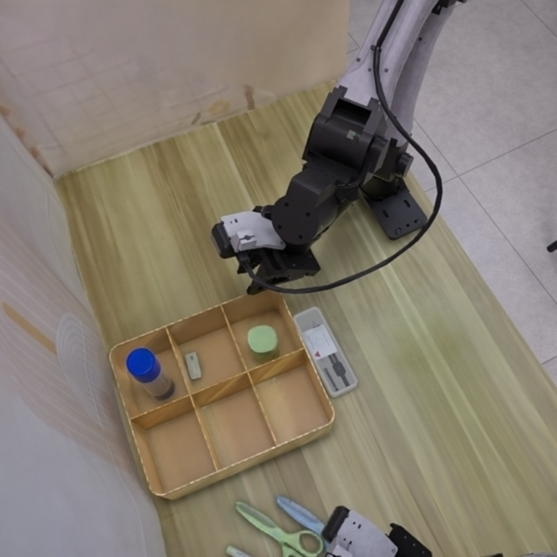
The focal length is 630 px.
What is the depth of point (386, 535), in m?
0.712
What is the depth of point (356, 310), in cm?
95.9
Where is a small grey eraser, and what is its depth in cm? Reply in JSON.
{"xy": [195, 365], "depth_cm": 92.3}
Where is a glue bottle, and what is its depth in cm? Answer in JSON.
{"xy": [159, 390], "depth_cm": 86.4}
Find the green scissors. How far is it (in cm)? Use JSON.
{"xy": [294, 539], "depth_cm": 82.0}
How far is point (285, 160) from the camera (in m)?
1.084
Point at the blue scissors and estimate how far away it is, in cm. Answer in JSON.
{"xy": [292, 511], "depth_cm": 83.4}
